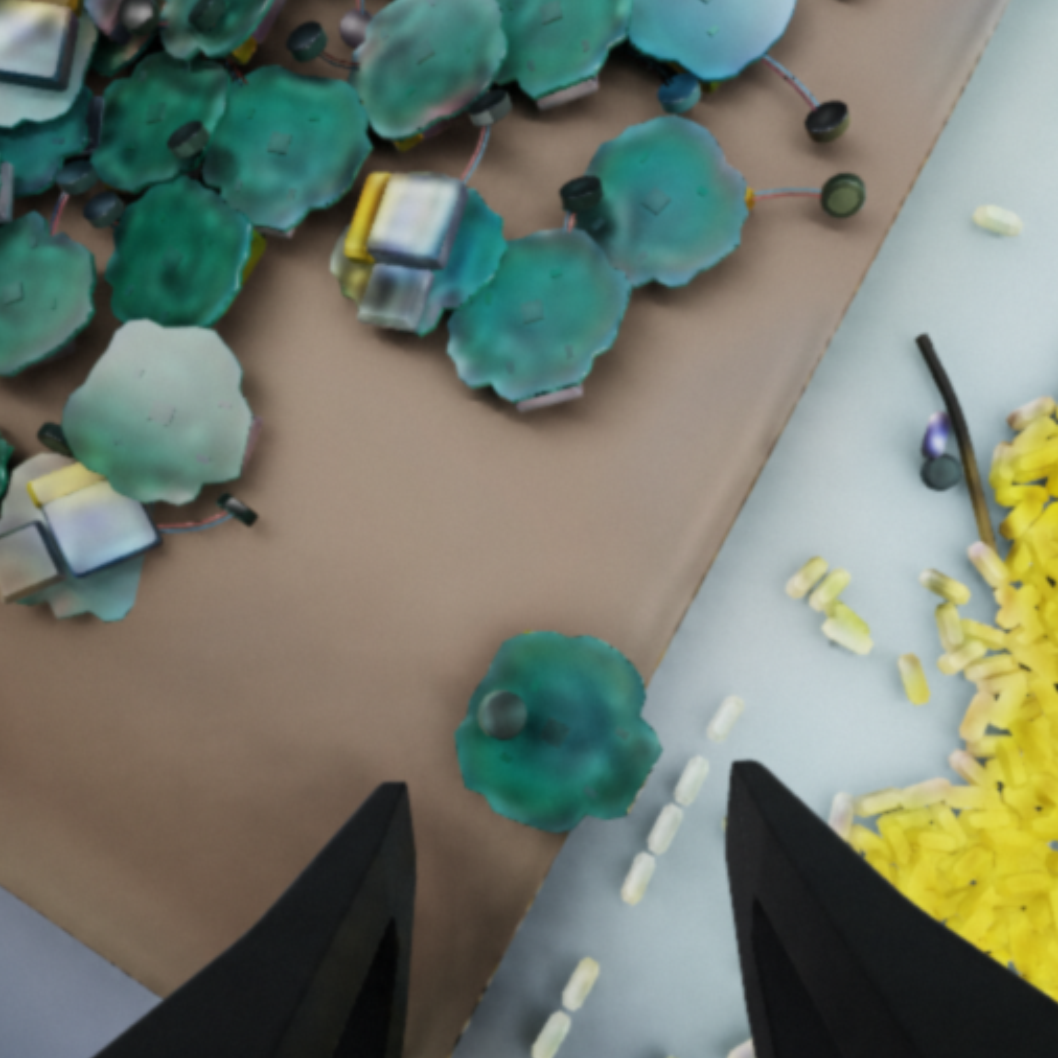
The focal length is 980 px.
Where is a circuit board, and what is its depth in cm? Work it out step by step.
Location: (576, 703)
Edges: (518, 821), (606, 644)
Apparent size = sqrt((606 - 518)^2 + (821 - 644)^2) = 198 px
Actual size: about 2.5 cm
Depth = focal length * actual size / apparent size = 980 * 2.5 / 198 = 12.4 cm
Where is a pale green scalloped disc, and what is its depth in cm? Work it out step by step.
Location: (180, 406)
Edges: (48, 603), (237, 359)
Apparent size = sqrt((237 - 48)^2 + (603 - 359)^2) = 309 px
Actual size: about 4.4 cm
Depth = focal length * actual size / apparent size = 980 * 4.4 / 309 = 14.0 cm
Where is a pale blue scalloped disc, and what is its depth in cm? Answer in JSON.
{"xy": [716, 21], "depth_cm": 14.1}
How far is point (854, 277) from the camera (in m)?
0.138
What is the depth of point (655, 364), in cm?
13.9
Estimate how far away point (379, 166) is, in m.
0.150
